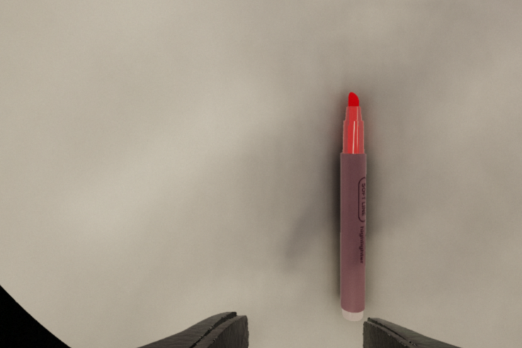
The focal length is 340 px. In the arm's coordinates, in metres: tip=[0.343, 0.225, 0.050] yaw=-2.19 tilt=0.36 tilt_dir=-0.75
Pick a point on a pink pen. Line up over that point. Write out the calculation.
Pink pen: pixel (355, 307)
Going straight down, the gripper lands at: (291, 255)
Error right in the image ~ 0.028 m
Error up in the image ~ -0.020 m
Image right, in the arm's axes = (cos(yaw), sin(yaw)) = (cos(-2.19), sin(-2.19)) = (-0.580, -0.814)
Image up, in the arm's axes = (-sin(yaw), cos(yaw)) = (0.814, -0.580)
Move = error right * image right + error up * image up = 0.028 * (-0.580, -0.814) + (-0.020) * (0.814, -0.580) = (-0.033, -0.011) m
New position = tip + move = (0.343, 0.225) + (-0.033, -0.011) = (0.310, 0.214) m
Distance to move = sqrt((-0.033)**2 + (-0.011)**2) = 0.035 m
Lined up to begin with (within 0.02 m)? 0.035 >= 0.02, so no
